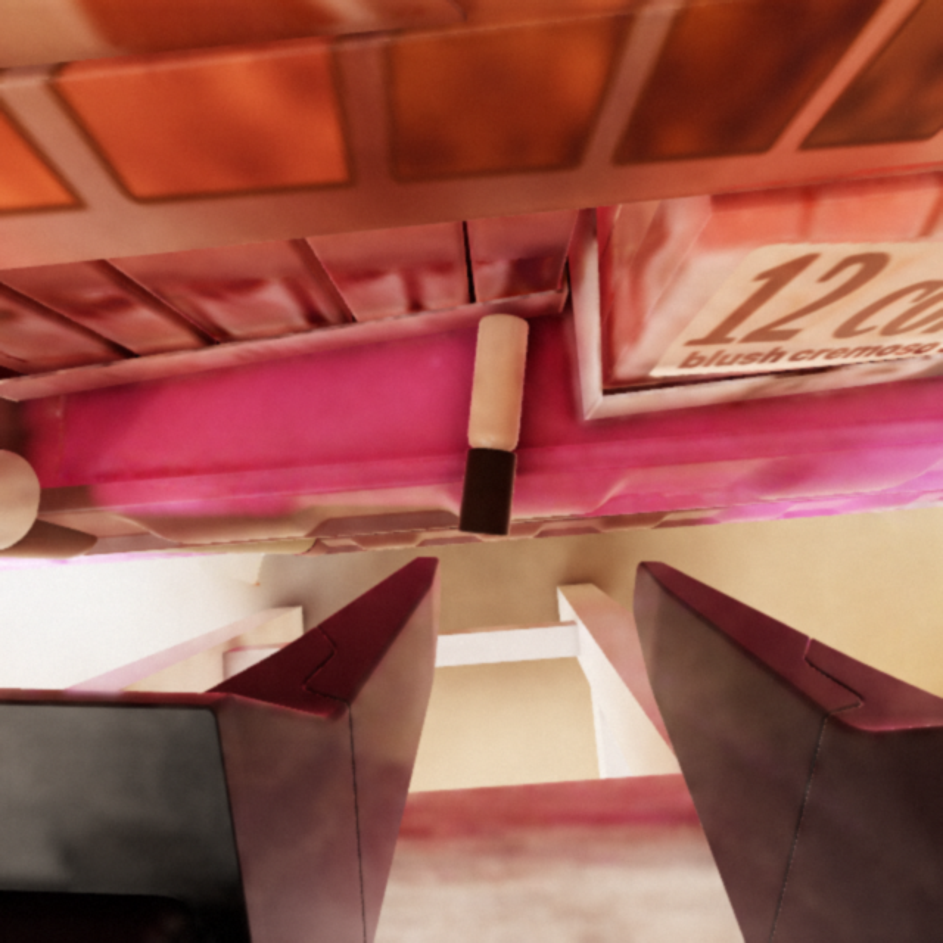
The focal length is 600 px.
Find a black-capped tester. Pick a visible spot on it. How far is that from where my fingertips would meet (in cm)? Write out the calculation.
Where the fingertips would meet: pixel (536, 587), depth ≈ 10.9 cm
Black-capped tester: pixel (504, 342), depth ≈ 16.9 cm
Ahead = object depth - fingertip depth = 16.9 - 10.9 = 6.0 cm
Right of the fingertips ≈ -0.3 cm
Down from the fingertips ≈ -5.8 cm
Distance = √(ahead² + right² + down²) = √(6.0² + (-0.3)² + (-5.8)²) = 8.4 cm
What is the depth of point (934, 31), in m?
0.061
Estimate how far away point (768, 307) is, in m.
0.125
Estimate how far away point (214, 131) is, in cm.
6.6
